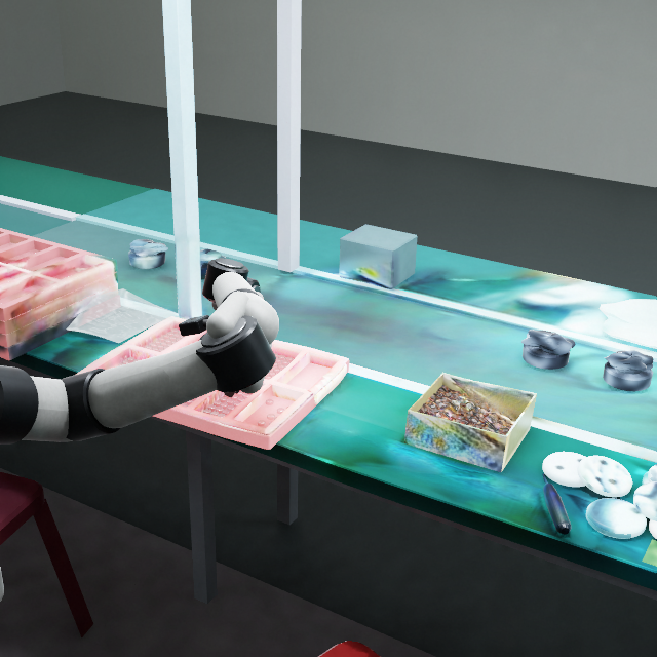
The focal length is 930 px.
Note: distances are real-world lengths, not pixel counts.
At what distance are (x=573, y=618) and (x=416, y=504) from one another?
1.032 metres

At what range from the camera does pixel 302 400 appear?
1.629 m

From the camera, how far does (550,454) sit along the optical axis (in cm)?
151.8

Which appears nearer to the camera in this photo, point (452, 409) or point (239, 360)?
point (239, 360)

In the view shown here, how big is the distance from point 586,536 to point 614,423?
0.359 m

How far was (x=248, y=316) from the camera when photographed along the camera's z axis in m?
1.190

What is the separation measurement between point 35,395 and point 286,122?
1.187 metres

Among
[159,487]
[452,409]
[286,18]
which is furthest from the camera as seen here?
[159,487]

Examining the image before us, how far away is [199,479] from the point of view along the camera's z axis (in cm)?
212.9

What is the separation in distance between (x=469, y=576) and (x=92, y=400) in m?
1.478

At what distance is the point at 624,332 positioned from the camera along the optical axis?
1927mm

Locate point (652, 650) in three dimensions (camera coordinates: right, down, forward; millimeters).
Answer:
(757, 752, 2175)

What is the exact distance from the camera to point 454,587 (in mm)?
2357

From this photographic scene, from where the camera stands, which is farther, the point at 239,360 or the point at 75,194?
the point at 75,194

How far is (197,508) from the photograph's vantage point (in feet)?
7.118

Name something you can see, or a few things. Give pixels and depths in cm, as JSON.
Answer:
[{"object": "grey box", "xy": [379, 265], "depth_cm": 215.3}, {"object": "pale upright post", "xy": [181, 203], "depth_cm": 185.0}]

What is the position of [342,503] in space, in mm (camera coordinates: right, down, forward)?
(40, 502, 2670)

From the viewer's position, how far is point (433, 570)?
241.5 cm
